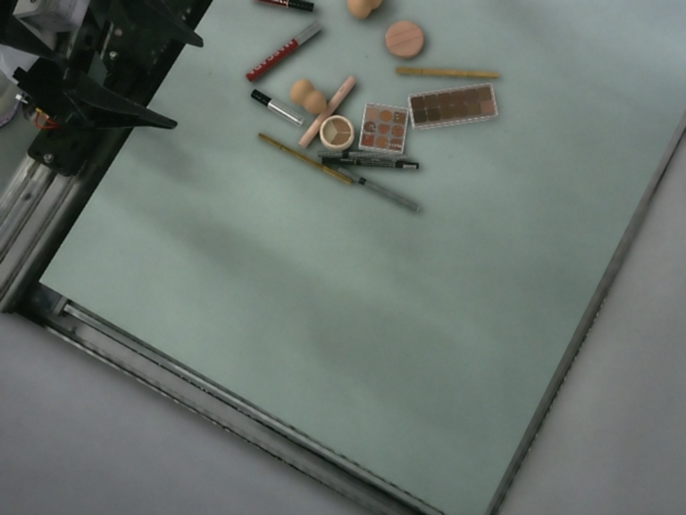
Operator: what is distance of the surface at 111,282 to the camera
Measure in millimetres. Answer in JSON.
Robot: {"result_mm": 906}
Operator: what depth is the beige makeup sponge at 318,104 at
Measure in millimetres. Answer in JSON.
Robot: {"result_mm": 911}
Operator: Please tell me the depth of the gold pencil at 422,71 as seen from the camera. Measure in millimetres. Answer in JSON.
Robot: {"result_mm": 943}
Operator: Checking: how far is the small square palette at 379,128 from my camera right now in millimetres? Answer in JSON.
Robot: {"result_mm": 926}
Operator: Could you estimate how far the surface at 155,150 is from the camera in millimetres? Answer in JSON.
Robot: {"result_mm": 932}
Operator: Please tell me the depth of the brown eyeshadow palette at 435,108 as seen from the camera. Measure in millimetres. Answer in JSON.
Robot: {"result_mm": 929}
